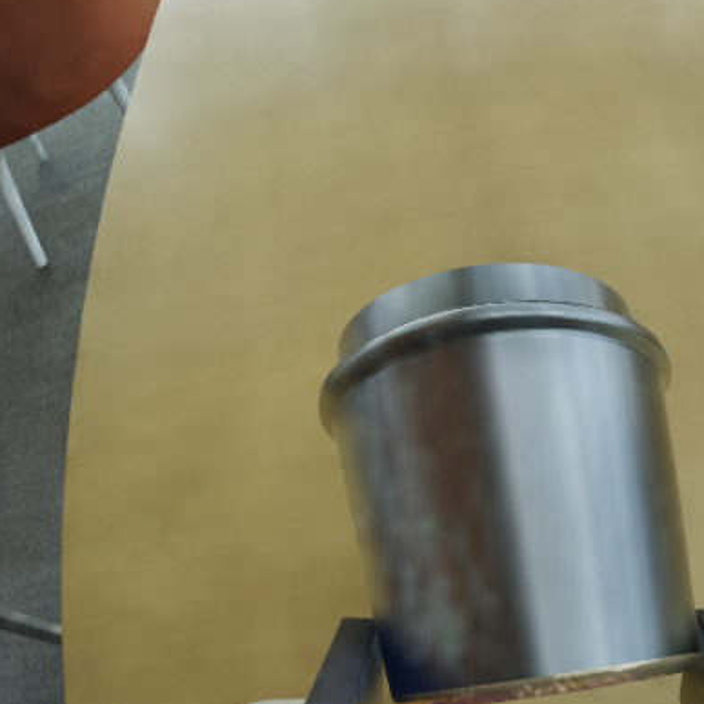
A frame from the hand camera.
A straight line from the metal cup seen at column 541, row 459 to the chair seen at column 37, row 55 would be 118 cm long.
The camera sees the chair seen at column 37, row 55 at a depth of 100 cm.
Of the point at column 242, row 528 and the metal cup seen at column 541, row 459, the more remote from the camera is the point at column 242, row 528.
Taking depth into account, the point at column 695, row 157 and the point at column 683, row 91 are 5 cm apart.
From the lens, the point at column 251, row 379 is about 26 cm away.
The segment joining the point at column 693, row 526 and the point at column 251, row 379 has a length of 17 cm.
